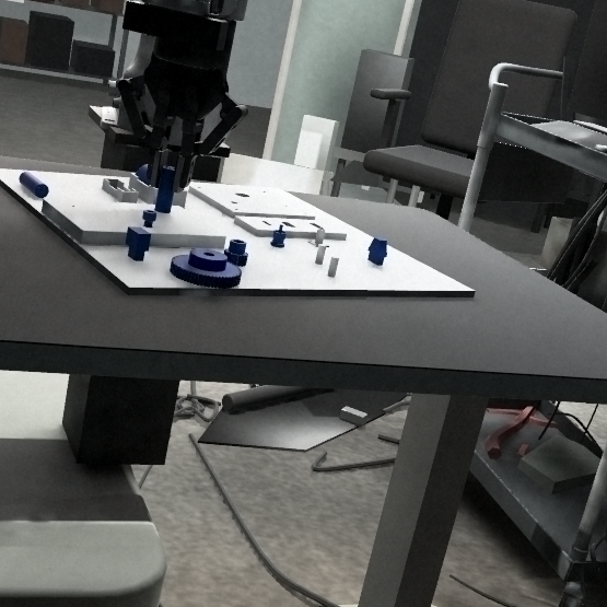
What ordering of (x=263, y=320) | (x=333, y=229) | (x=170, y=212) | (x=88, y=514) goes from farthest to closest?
(x=88, y=514) > (x=333, y=229) > (x=170, y=212) > (x=263, y=320)

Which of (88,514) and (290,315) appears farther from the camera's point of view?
(88,514)

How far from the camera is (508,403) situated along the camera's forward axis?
2.692m

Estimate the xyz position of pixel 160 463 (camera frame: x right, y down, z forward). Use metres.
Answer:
(-0.226, 0.252, 1.707)

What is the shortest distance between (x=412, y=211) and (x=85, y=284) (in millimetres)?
670

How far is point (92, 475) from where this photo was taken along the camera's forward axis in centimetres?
163.3

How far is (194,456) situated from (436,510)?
3.955ft

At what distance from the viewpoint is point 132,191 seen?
1.156 meters

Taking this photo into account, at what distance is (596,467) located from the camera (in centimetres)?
245.9

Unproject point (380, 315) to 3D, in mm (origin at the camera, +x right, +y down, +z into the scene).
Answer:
(68, 11, 980)

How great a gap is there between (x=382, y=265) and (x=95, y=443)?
711 mm

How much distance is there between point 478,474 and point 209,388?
777mm

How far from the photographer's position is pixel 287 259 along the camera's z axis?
3.509 feet

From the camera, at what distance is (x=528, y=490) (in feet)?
7.671

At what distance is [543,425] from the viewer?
8.717ft

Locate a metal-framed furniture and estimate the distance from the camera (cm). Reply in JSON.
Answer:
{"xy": [510, 166], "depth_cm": 246.8}

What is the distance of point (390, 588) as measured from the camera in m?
1.305

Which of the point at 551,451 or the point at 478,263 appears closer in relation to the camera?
the point at 478,263
